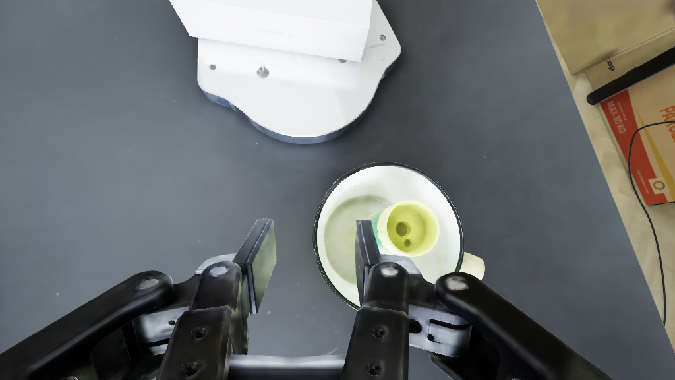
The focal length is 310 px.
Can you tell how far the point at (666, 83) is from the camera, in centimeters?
96.7
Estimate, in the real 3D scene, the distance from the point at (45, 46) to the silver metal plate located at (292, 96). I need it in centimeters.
23.3
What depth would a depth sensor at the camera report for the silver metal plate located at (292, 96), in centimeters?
27.4
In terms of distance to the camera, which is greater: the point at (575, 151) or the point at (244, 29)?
point at (575, 151)
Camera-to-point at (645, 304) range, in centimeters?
28.8
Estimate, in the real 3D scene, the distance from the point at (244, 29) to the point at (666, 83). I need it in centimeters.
133.2
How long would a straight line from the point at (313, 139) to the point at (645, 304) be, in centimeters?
34.4
